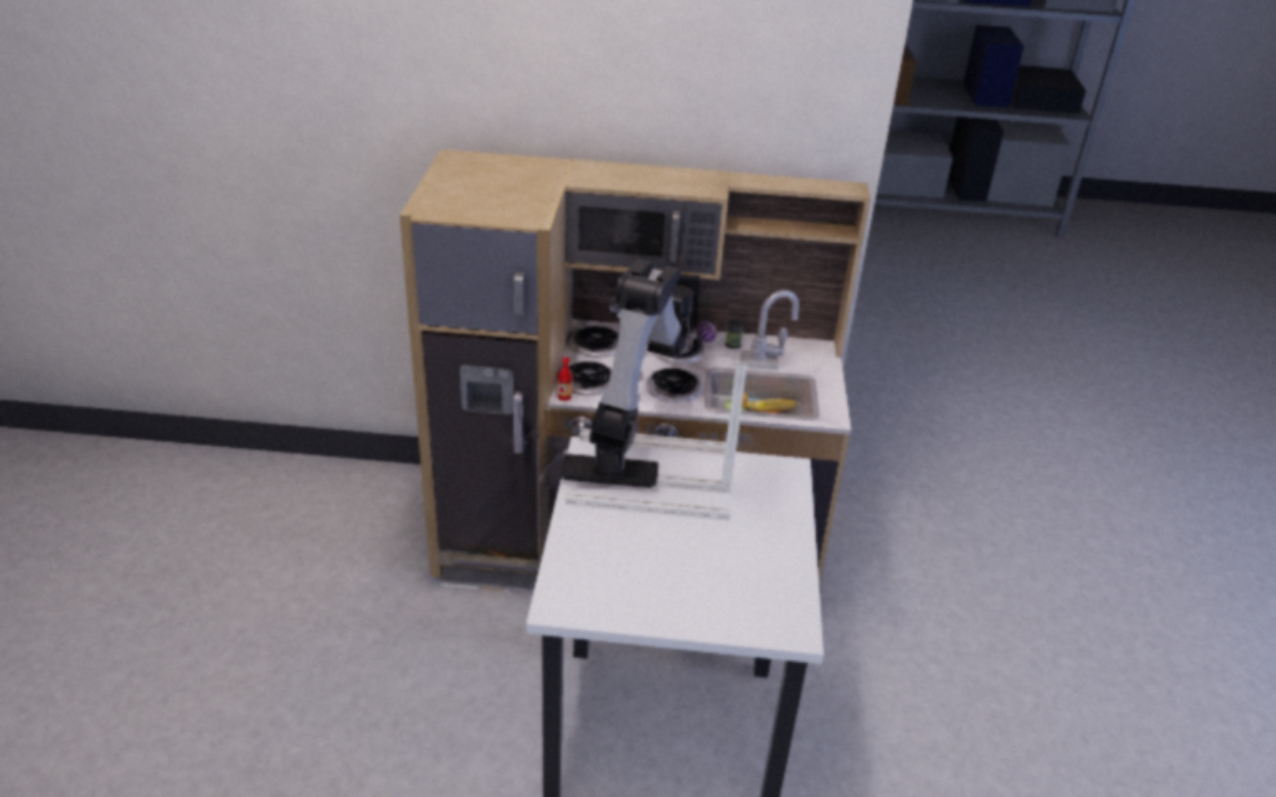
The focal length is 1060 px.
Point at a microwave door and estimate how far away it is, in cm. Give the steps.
Pixel: (622, 221)
Edges: (565, 226), (682, 236)
Apparent size = √((682 − 565)² + (236 − 226)²) = 117 px
Real size ≈ 26.9 cm
Depth = focal length × real size / apparent size = 1060 × 26.9 / 117 = 243.7 cm
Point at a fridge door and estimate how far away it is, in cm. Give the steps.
Pixel: (489, 425)
Edges: (431, 445), (537, 445)
Apparent size = 537 − 431 = 106 px
Real size ≈ 25.4 cm
Depth = focal length × real size / apparent size = 1060 × 25.4 / 106 = 254.0 cm
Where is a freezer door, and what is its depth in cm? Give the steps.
Pixel: (447, 283)
Edges: (415, 273), (536, 283)
Apparent size = √((536 − 415)² + (283 − 273)²) = 121 px
Real size ≈ 25.9 cm
Depth = focal length × real size / apparent size = 1060 × 25.9 / 121 = 226.9 cm
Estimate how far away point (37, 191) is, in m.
2.772
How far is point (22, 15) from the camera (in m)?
2.511
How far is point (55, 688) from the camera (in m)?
2.444
